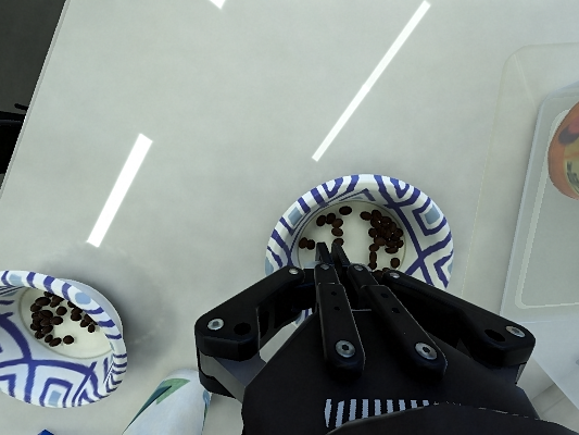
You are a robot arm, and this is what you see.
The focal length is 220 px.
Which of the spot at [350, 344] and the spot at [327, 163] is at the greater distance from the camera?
the spot at [327, 163]
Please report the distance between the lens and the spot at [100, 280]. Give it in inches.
~9 in
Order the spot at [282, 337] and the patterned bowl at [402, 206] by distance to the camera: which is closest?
the patterned bowl at [402, 206]
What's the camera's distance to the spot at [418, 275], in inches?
~7 in
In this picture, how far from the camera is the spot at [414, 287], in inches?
~4 in
